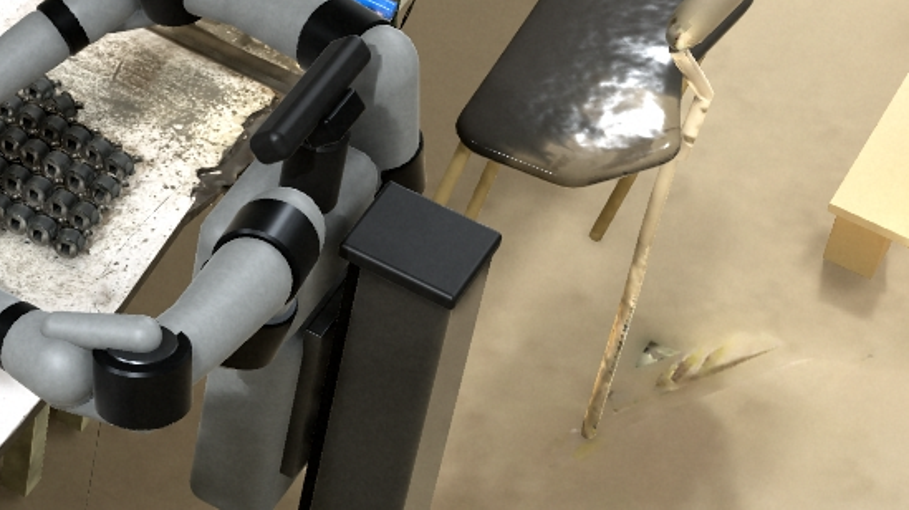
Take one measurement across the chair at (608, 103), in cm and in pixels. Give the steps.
Actual span ≈ 27.5 cm
Edges: (500, 54), (693, 142)
Span in pixels = √((693 - 500)² + (142 - 54)²) = 212 px
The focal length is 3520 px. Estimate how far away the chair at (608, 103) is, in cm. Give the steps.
Distance = focal length · actual span / span in pixels = 3520 · 27.5 / 212 = 456.6 cm
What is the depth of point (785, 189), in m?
5.31
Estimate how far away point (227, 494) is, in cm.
363.1
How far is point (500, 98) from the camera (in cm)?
448.2
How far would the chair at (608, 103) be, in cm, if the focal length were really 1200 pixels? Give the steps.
Distance = focal length · actual span / span in pixels = 1200 · 27.5 / 212 = 155.7 cm
